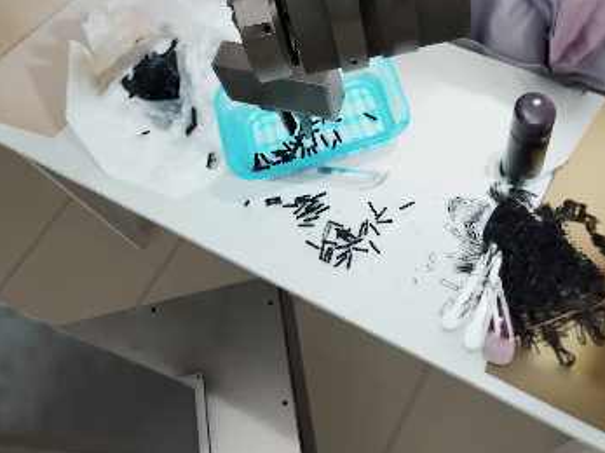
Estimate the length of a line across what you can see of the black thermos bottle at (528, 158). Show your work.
Physical span ≈ 5.6 cm
Edges: (505, 152), (543, 162)
Span in the image = sqrt((543 - 505)^2 + (162 - 152)^2) = 39 px
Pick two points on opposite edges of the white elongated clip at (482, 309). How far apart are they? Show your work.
Physical span ≈ 14.9 cm
Edges: (469, 349), (501, 252)
Span in the image = sqrt((501 - 469)^2 + (349 - 252)^2) = 102 px
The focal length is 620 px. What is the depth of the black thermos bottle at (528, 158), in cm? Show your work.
Distance = focal length * physical span / span in the image = 620 * 5.6 / 39 = 89.0 cm
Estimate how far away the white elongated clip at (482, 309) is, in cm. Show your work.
Distance = focal length * physical span / span in the image = 620 * 14.9 / 102 = 90.6 cm
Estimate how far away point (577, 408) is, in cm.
81.9
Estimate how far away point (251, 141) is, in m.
1.040
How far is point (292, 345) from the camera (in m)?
1.289
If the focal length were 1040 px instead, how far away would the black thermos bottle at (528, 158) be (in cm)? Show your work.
Distance = focal length * physical span / span in the image = 1040 * 5.6 / 39 = 149.3 cm
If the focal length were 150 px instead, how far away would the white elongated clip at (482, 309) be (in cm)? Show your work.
Distance = focal length * physical span / span in the image = 150 * 14.9 / 102 = 21.9 cm
